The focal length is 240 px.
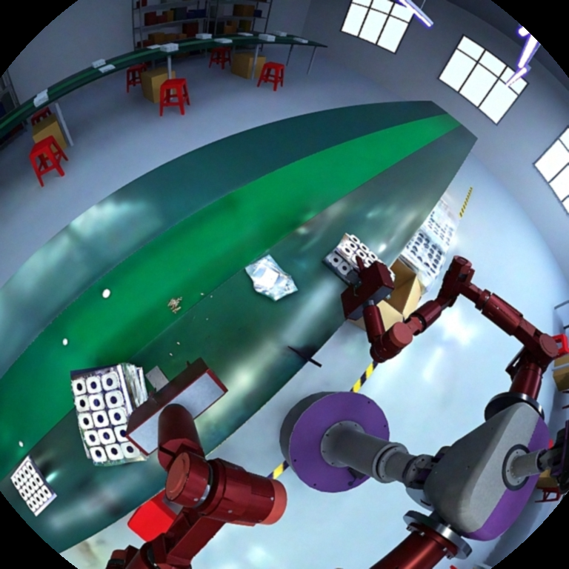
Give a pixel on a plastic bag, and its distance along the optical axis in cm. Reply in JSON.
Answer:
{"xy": [284, 284], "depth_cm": 75.8}

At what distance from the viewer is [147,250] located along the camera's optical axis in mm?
727

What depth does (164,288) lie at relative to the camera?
27.17 inches

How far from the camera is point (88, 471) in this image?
1.293ft

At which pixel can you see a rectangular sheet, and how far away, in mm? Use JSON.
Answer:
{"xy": [108, 421], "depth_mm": 381}

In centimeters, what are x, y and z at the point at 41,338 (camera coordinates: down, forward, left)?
(18.6, 51.2, 83.1)

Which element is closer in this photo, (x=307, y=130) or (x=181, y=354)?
(x=181, y=354)

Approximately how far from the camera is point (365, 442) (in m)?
0.76

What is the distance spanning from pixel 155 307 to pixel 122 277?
0.558 ft

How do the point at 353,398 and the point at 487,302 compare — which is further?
the point at 353,398

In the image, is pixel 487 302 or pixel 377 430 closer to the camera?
pixel 487 302

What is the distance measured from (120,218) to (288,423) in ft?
3.98

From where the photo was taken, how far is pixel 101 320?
602 millimetres

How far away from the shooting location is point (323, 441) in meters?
0.98

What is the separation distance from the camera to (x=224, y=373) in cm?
62.7

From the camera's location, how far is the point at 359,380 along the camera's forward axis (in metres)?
1.47

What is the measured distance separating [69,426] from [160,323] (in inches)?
18.82

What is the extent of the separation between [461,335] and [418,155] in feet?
5.24

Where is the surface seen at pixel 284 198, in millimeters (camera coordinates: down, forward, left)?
(-347, 932, 1)
